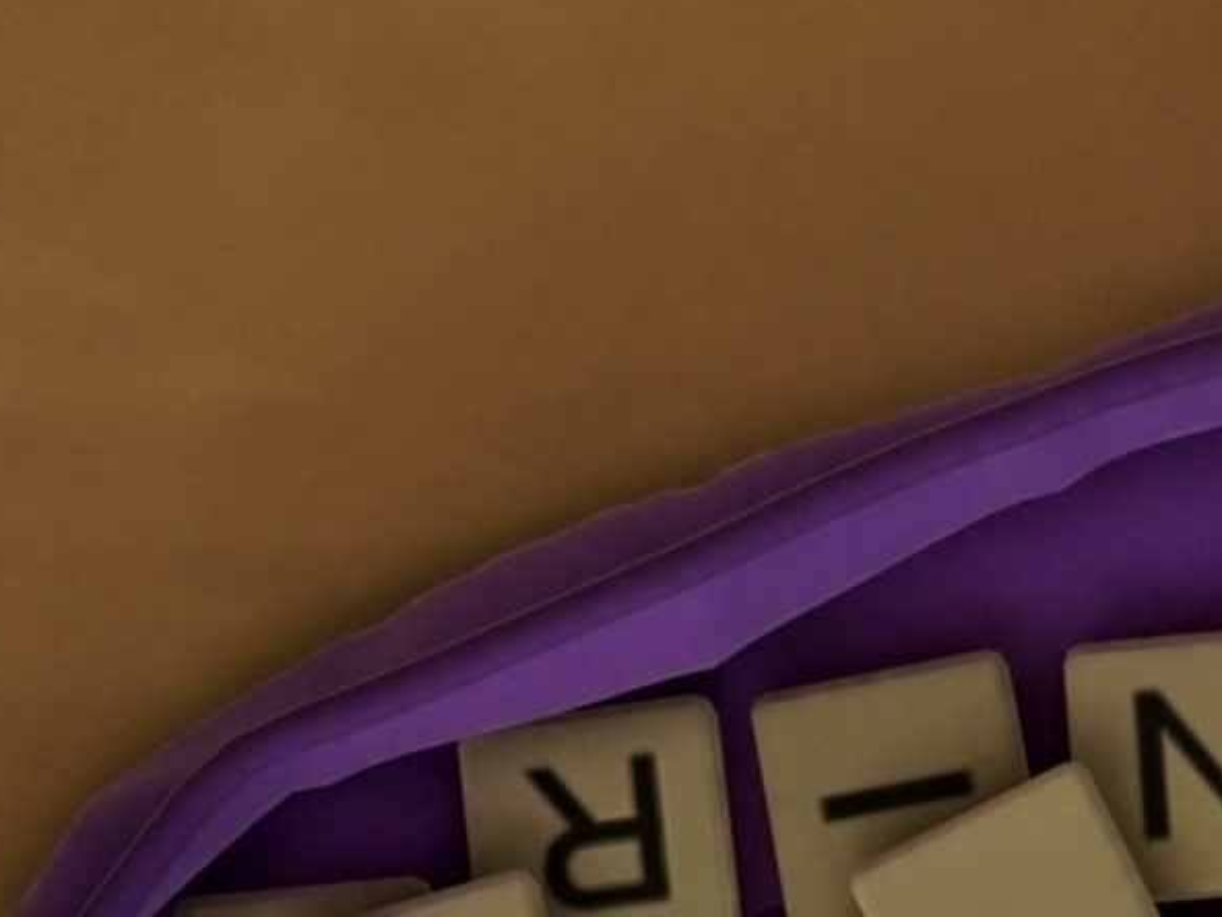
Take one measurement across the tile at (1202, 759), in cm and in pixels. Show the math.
Actual size ≈ 1.9 cm
Edges: (1192, 634), (1215, 898)
Size in the image = √((1215 - 1192)² + (898 - 634)²) = 265 px
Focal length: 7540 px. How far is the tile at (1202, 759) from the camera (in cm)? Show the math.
Distance from the camera = focal length · actual size / size in the image = 7540 · 1.9 / 265 = 54.1 cm
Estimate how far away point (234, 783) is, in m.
0.527
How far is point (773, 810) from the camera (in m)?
0.541
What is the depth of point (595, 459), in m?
0.577
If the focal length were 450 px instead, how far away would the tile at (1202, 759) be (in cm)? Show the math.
Distance from the camera = focal length · actual size / size in the image = 450 · 1.9 / 265 = 3.2 cm
